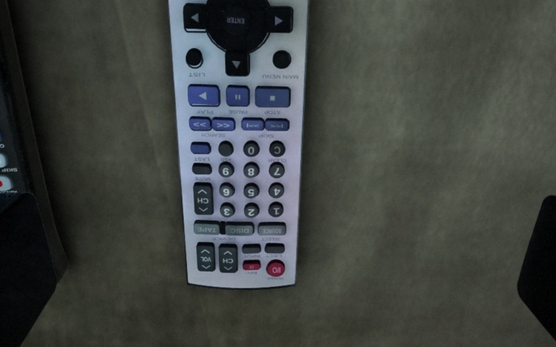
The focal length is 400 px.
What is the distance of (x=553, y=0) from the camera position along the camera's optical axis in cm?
15.9

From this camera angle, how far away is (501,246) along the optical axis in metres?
0.198

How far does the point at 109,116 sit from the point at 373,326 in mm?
166

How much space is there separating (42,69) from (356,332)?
0.633 feet

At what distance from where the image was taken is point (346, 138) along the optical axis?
17.3cm

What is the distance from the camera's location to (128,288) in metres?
0.200

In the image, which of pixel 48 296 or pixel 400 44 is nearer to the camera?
pixel 48 296

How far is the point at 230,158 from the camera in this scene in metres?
0.161

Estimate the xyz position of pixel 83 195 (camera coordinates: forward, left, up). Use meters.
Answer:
(0.178, 0.087, -0.010)

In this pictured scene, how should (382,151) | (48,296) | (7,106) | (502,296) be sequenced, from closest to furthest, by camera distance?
(48,296) < (7,106) < (382,151) < (502,296)

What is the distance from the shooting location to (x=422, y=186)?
185mm

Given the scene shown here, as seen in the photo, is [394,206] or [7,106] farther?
[394,206]

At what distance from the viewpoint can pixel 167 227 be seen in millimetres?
186

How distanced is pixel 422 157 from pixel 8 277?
0.525 ft

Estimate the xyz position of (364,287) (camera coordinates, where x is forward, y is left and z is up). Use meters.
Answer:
(0.205, -0.043, -0.057)

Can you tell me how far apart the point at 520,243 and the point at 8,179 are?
22.6 cm

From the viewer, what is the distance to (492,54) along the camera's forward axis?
16.5 cm
